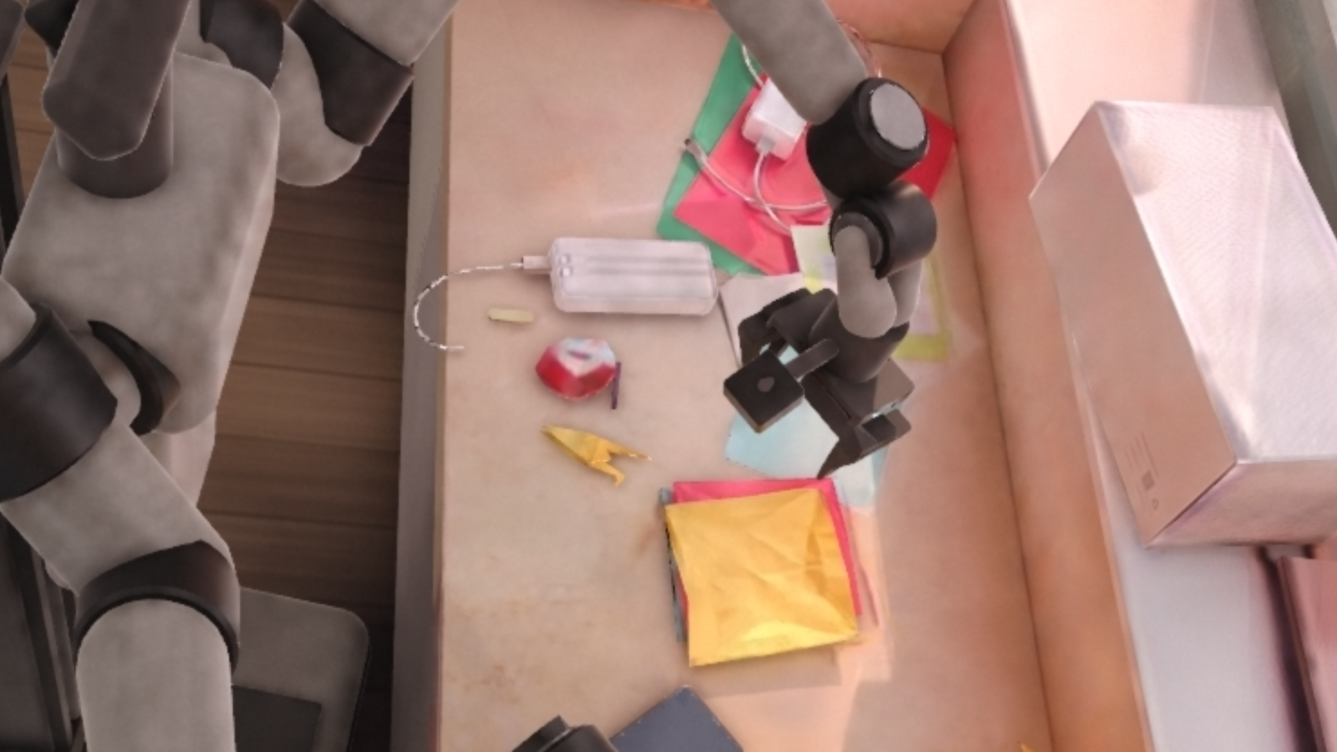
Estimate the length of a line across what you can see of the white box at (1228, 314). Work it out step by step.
True span: about 38.0 cm
Opposite edges: (1158, 102), (1304, 544)
Span in pixels = sqrt((1304 - 1158)^2 + (544 - 102)^2) = 465 px
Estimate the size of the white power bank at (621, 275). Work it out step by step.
True span: about 15.4 cm
Opposite edges: (550, 274), (714, 278)
Span in pixels = sqrt((714 - 550)^2 + (278 - 274)^2) = 164 px
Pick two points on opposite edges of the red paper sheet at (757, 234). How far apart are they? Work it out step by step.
True span: about 12.6 cm
Opposite edges: (687, 190), (797, 259)
Span in pixels = sqrt((797 - 687)^2 + (259 - 190)^2) = 130 px
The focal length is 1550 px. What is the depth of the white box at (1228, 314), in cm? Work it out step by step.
Distance = focal length * true span / span in pixels = 1550 * 38.0 / 465 = 126.7 cm
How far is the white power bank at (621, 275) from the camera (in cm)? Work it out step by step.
Distance = focal length * true span / span in pixels = 1550 * 15.4 / 164 = 145.5 cm
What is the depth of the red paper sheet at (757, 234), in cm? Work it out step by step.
Distance = focal length * true span / span in pixels = 1550 * 12.6 / 130 = 150.2 cm
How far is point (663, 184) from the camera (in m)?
1.502
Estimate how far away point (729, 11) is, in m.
0.996
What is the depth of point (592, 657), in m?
1.266
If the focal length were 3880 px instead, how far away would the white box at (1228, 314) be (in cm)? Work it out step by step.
Distance = focal length * true span / span in pixels = 3880 * 38.0 / 465 = 317.1 cm
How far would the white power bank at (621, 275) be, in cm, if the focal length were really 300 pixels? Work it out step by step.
Distance = focal length * true span / span in pixels = 300 * 15.4 / 164 = 28.2 cm
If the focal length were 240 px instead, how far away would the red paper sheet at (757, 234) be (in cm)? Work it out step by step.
Distance = focal length * true span / span in pixels = 240 * 12.6 / 130 = 23.3 cm
